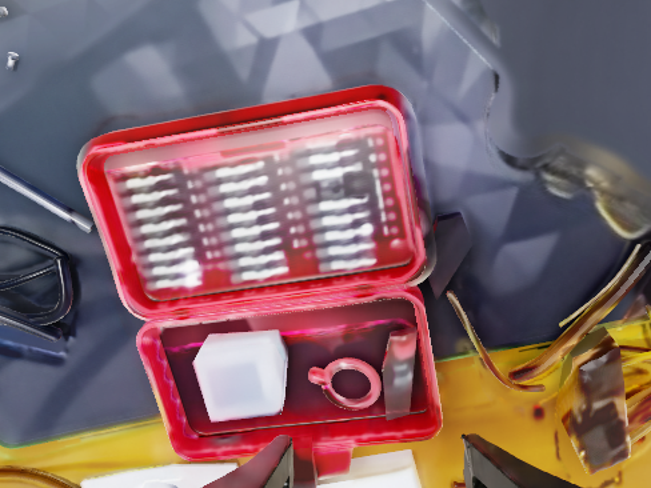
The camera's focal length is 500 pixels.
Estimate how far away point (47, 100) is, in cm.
26.2
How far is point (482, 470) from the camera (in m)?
0.139
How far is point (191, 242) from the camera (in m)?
0.269
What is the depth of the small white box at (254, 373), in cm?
29.2
